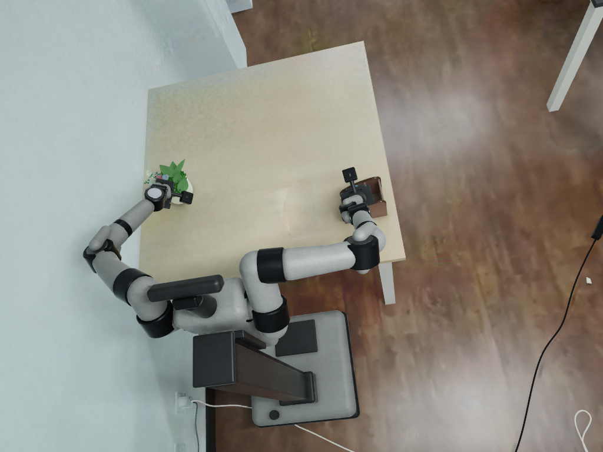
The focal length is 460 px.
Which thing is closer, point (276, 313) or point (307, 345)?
point (276, 313)

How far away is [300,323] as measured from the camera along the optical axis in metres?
2.195

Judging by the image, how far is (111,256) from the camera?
1.279 metres

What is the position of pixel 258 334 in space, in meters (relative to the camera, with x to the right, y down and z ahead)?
(-0.124, 0.311, 1.330)

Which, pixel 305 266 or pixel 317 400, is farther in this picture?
pixel 317 400

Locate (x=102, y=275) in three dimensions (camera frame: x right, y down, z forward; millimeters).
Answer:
(-529, 130, 1233)

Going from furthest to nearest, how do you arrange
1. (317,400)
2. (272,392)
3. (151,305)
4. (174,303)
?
(317,400)
(272,392)
(151,305)
(174,303)

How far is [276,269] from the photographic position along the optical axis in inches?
43.21

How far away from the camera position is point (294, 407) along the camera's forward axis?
81.17 inches

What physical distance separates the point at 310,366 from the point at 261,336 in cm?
83.2

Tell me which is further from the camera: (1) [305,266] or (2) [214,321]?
(2) [214,321]

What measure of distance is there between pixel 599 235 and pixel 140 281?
212.9 centimetres

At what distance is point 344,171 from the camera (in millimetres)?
1518

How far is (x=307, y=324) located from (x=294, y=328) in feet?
0.201

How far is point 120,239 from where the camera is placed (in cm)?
139.7

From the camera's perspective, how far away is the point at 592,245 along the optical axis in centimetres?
224.5

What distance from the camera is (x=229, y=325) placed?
121.2 centimetres

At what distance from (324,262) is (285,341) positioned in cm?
117.1

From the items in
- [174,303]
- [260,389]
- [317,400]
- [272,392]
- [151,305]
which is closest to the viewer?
[174,303]

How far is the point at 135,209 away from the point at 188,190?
0.420 metres

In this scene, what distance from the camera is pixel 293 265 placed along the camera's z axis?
1098 mm

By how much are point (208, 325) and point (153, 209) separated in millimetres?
515

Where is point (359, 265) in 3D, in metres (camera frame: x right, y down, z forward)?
(0.140, 0.096, 1.119)
